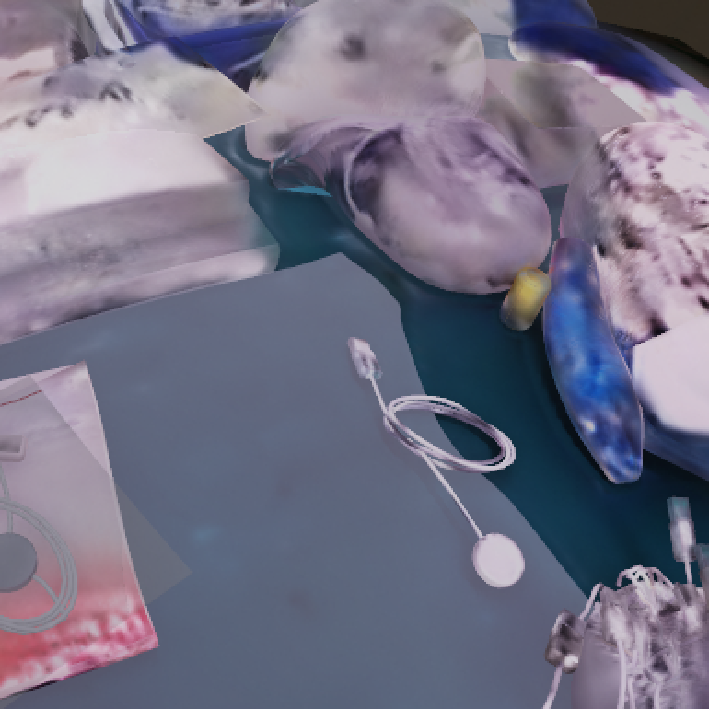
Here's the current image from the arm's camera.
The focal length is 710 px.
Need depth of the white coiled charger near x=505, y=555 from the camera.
Roughly 341 mm

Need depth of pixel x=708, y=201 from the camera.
Roughly 456 mm

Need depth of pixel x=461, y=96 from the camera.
Roughly 632 mm

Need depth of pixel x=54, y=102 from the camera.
Roughly 453 mm

